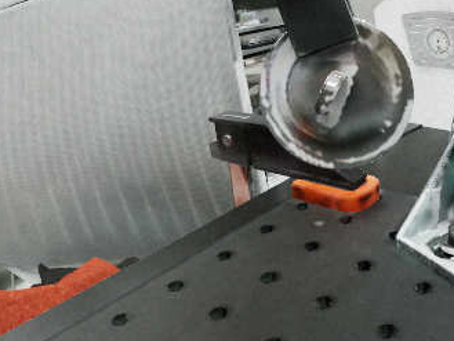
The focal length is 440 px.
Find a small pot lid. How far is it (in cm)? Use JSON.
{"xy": [322, 112], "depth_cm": 13.4}
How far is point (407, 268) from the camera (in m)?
0.15
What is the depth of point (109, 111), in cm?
52.0
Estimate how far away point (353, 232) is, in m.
0.18
